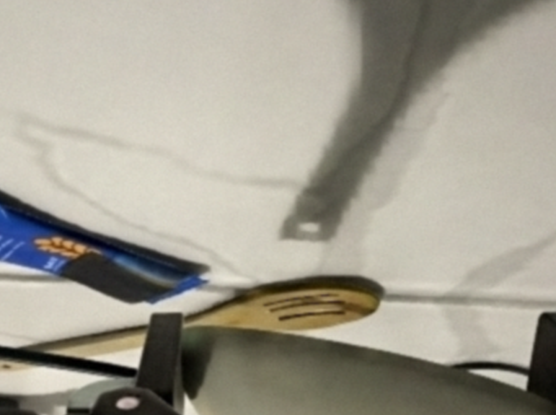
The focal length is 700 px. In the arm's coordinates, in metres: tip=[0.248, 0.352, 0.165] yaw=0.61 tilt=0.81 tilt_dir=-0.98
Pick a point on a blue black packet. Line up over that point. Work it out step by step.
Blue black packet: at (80, 254)
Going straight down, the gripper lands at: (326, 30)
Offset right in the picture ≈ -0.097 m
Offset up in the picture ≈ -0.140 m
Picture right, in the arm's axes = (cos(yaw), sin(yaw)) = (cos(0.61), sin(0.61)) = (0.820, 0.573)
Picture up, in the arm's axes = (-sin(yaw), cos(yaw)) = (-0.573, 0.820)
Move = offset right × picture right + offset up × picture up = -0.097 × (0.820, 0.573) + (-0.140) × (-0.573, 0.820) = (0.001, -0.170) m
Goal = tip + move = (0.248, 0.352) + (0.001, -0.170) = (0.249, 0.182) m
Distance to move = √(0.001² + (-0.170)²) = 0.170 m
Lined up to begin with (within 0.02 m)? 0.170 ≥ 0.02, so no
